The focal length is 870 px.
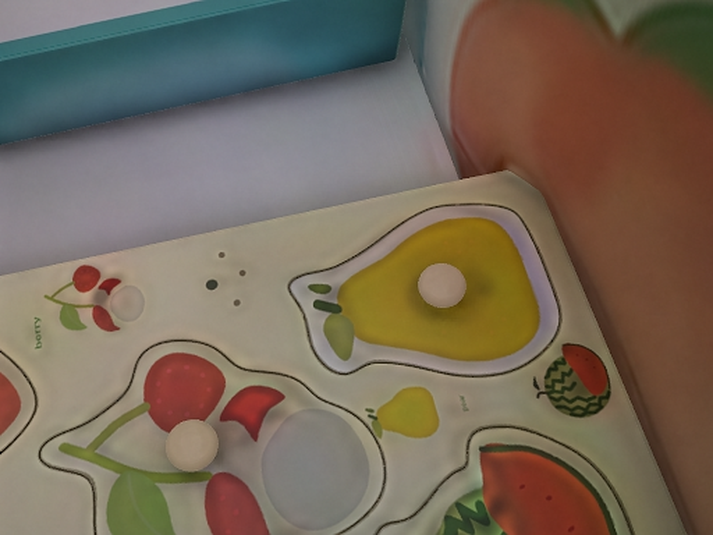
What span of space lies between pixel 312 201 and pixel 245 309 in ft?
0.133

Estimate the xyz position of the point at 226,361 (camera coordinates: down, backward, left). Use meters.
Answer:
(0.023, -0.215, 0.032)

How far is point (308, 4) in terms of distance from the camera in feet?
0.780

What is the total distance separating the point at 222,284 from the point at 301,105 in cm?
6.7

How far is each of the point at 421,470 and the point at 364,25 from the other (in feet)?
0.415

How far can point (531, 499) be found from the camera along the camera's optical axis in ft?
0.652

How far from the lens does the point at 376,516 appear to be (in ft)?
0.647

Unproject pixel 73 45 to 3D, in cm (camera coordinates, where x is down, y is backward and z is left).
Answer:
(-5.9, -23.0, 7.5)

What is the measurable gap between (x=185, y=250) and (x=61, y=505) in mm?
70

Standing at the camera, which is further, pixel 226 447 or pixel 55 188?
pixel 55 188

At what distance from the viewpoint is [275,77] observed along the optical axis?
259mm

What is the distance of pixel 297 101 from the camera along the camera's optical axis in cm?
26.2

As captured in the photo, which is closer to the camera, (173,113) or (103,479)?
(103,479)

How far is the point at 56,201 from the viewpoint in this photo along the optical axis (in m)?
0.245

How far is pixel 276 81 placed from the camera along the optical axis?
0.855ft

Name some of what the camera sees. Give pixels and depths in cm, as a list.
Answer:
- beige fruit puzzle board (81,316): 22.1 cm

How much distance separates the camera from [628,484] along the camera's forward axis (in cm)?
20.0
